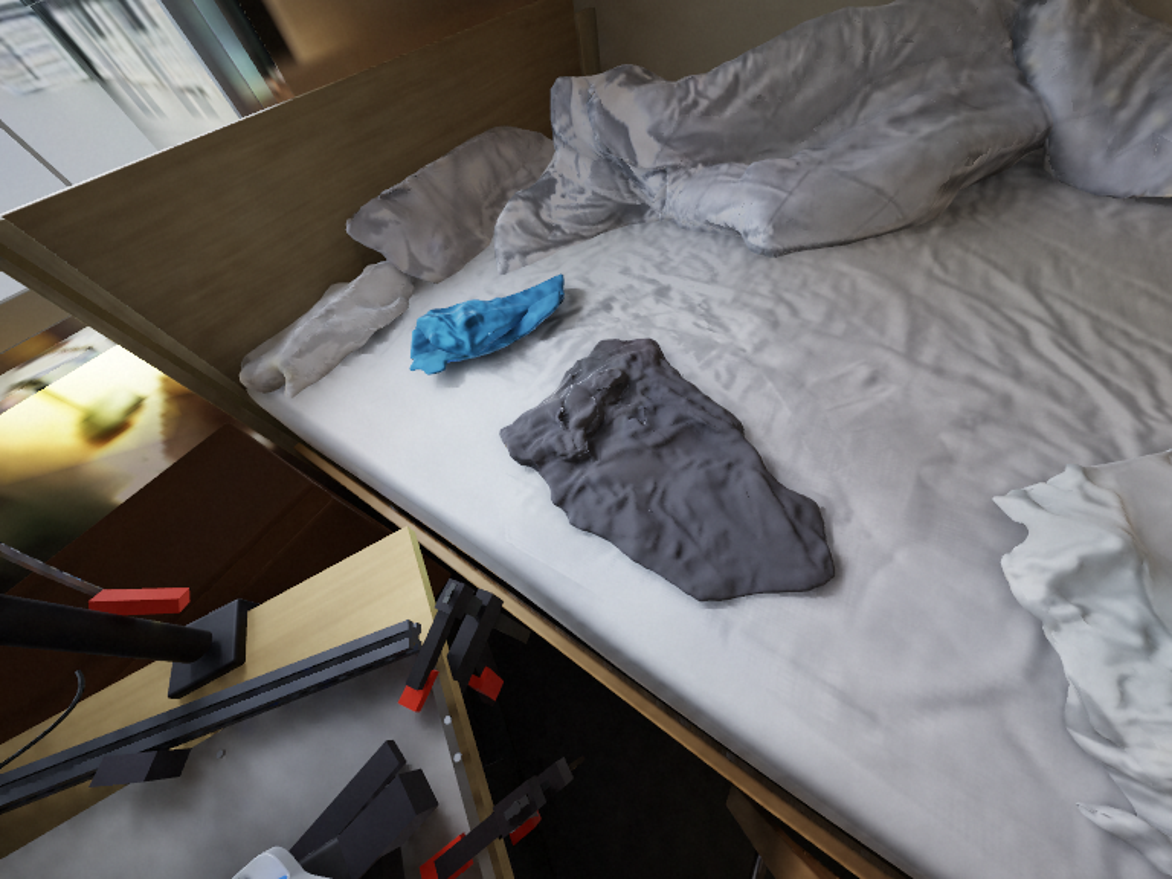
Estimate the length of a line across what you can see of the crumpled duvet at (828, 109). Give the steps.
Actual span ≈ 45.1 cm
Edges: (814, 18), (849, 243)
Span in pixels = √((849 − 814)² + (243 − 18)²) = 228 px
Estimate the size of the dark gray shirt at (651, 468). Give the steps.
Actual span ≈ 42.4 cm
Edges: (564, 375), (767, 593)
Span in pixels = √((767 − 564)² + (593 − 375)²) = 298 px
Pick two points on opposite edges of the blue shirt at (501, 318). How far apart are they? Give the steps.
Actual span ≈ 30.8 cm
Edges: (410, 349), (564, 298)
Span in pixels = √((564 − 410)² + (349 − 298)²) = 162 px
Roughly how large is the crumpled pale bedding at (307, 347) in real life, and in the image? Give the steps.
Actual span ≈ 39.0 cm
Edges: (254, 390), (401, 271)
Span in pixels = √((401 − 254)² + (390 − 271)²) = 189 px
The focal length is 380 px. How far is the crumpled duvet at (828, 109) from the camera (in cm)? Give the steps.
Depth = focal length × actual span / span in pixels = 380 × 45.1 / 228 = 75.2 cm
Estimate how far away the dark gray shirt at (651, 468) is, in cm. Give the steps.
Depth = focal length × actual span / span in pixels = 380 × 42.4 / 298 = 54.1 cm
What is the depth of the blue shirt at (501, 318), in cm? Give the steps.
Depth = focal length × actual span / span in pixels = 380 × 30.8 / 162 = 72.2 cm
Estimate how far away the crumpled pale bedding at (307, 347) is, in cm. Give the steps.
Depth = focal length × actual span / span in pixels = 380 × 39.0 / 189 = 78.4 cm
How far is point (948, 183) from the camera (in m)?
0.723
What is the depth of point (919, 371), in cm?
57.9
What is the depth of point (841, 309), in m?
0.675
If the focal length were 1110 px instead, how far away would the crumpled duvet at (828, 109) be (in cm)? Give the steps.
Depth = focal length × actual span / span in pixels = 1110 × 45.1 / 228 = 219.6 cm
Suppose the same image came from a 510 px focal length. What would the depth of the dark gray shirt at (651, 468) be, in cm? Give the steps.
Depth = focal length × actual span / span in pixels = 510 × 42.4 / 298 = 72.6 cm
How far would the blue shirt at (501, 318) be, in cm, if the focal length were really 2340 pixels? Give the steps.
Depth = focal length × actual span / span in pixels = 2340 × 30.8 / 162 = 444.9 cm
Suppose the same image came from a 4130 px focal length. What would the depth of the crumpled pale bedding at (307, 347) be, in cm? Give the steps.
Depth = focal length × actual span / span in pixels = 4130 × 39.0 / 189 = 852.2 cm
